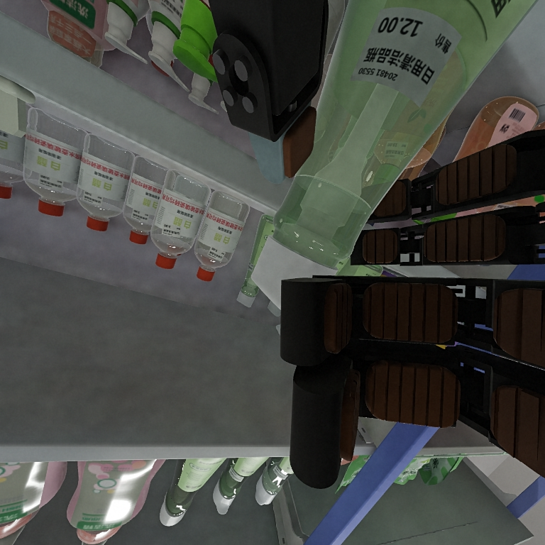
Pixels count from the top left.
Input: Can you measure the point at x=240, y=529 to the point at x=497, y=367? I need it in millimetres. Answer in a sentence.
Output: Measured in 3D, the distance from the point at x=240, y=529 to the point at x=497, y=367 is 648 millimetres.
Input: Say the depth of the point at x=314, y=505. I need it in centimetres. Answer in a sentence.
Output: The camera is separated from the point at x=314, y=505 by 49.7 centimetres.
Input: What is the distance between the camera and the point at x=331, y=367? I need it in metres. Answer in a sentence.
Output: The camera is separated from the point at x=331, y=367 by 0.052 metres.
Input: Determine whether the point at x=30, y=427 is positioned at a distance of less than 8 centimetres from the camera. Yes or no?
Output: No
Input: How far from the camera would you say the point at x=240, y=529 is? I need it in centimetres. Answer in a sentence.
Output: The point at x=240, y=529 has a depth from the camera of 40.8 centimetres.
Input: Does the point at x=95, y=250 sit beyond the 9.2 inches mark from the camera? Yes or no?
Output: Yes
